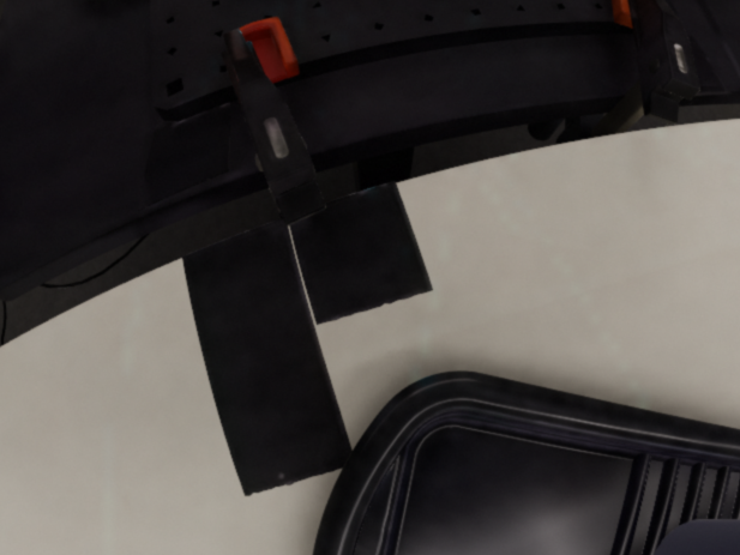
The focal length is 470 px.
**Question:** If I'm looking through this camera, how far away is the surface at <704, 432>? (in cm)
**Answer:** about 14.4 cm

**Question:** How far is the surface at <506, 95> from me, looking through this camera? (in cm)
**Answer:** about 21.3 cm

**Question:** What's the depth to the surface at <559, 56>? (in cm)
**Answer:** about 21.9 cm

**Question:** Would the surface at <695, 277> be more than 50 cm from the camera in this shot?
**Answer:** nope

